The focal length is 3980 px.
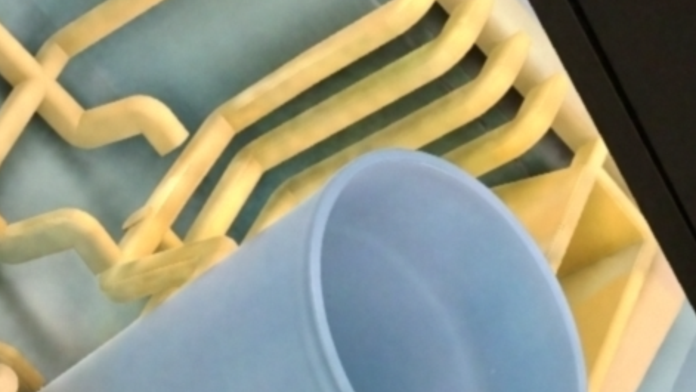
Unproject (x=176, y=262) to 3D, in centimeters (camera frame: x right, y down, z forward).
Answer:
(-2.4, 0.9, 55.1)

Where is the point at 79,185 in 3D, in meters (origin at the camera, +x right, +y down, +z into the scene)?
(-0.040, -0.002, 0.599)

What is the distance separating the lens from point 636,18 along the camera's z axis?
0.243 metres

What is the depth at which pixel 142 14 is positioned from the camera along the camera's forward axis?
59.9 centimetres

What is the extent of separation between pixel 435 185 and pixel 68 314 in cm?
9.4

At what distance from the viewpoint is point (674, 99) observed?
0.244 meters

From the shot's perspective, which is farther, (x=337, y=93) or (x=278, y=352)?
(x=337, y=93)

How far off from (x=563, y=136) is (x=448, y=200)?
0.265 feet

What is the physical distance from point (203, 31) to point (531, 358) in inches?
4.00

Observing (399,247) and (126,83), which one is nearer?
(399,247)

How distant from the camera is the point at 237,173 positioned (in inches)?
23.31

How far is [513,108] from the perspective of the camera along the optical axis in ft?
1.937

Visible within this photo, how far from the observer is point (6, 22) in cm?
60.0

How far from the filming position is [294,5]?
58.8 cm

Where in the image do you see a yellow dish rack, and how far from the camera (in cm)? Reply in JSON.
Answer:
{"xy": [572, 207], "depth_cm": 57.9}

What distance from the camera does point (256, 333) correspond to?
1.608 ft

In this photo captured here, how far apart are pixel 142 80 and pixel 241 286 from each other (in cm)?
11.6
